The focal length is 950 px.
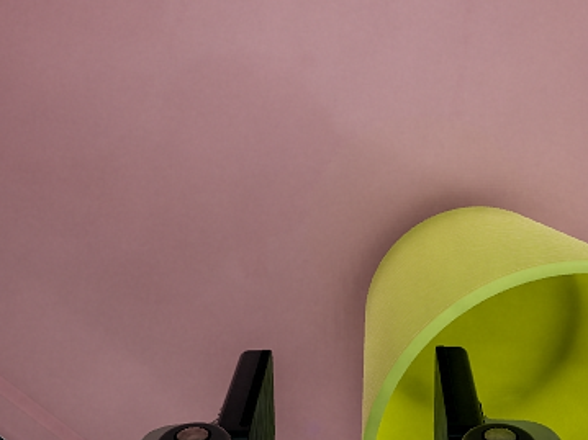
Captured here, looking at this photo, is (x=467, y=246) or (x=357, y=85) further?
(x=357, y=85)

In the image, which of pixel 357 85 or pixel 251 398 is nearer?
pixel 251 398

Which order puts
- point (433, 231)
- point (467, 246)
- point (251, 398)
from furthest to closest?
point (433, 231), point (467, 246), point (251, 398)

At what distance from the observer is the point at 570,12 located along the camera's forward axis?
0.752 feet

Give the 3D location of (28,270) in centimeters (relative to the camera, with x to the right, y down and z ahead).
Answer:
(-6.5, 1.2, 24.0)

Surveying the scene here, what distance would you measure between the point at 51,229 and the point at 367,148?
0.262 feet

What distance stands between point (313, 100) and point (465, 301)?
86 millimetres

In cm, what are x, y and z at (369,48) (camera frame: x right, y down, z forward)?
(1.8, -4.2, 22.9)

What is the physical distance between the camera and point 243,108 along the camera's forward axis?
23.2 centimetres

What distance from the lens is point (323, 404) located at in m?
0.254

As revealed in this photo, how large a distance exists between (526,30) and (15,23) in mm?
121

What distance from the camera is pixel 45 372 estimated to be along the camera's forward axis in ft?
0.812

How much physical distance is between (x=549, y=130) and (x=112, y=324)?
12.1 centimetres

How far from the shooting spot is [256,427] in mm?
167

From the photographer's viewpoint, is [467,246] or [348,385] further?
[348,385]

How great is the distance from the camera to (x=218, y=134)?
0.233 metres

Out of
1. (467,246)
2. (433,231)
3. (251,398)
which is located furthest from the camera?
(433,231)

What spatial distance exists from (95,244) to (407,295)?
86 millimetres

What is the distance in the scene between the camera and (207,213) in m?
0.238

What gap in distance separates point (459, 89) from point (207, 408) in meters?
0.106

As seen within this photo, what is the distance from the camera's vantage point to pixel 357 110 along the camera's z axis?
23.3 cm

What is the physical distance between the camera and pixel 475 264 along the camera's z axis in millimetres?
179

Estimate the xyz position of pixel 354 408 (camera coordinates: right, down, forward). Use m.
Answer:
(0.016, 0.051, 0.255)
